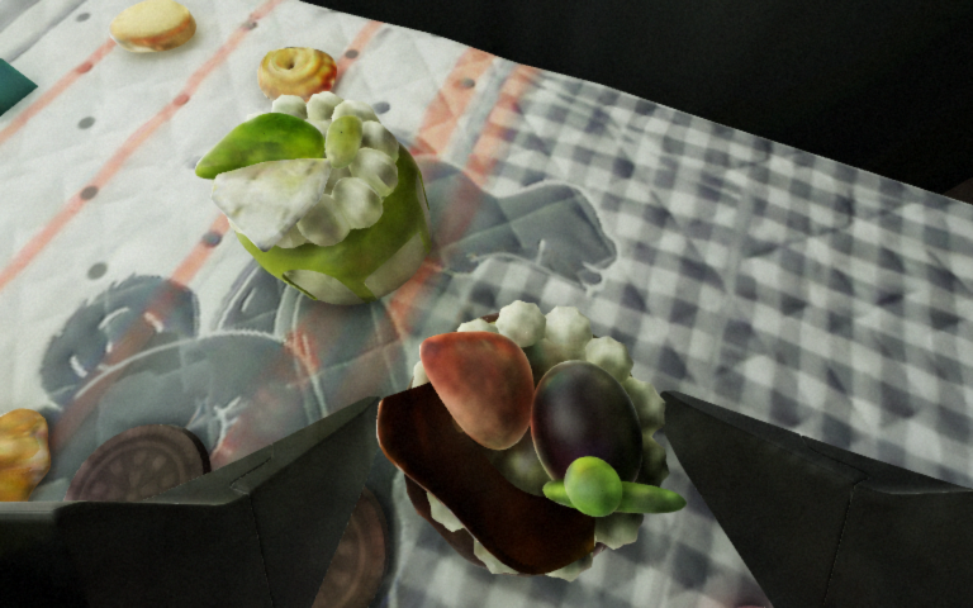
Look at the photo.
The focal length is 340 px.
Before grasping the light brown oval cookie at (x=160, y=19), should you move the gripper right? no
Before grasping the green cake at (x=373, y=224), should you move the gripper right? no
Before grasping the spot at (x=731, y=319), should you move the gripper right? yes
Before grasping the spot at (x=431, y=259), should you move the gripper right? no
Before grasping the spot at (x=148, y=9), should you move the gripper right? no
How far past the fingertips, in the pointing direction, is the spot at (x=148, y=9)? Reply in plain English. 12.8 cm.
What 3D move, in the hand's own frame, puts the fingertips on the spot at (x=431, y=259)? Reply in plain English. It's 3.4 cm left, 4.3 cm up and 4.9 cm forward.
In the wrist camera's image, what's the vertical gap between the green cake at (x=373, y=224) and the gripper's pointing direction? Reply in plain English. Offset is 5.7 cm up.
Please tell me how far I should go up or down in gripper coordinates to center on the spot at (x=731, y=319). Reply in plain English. Move the gripper 2.0 cm up.
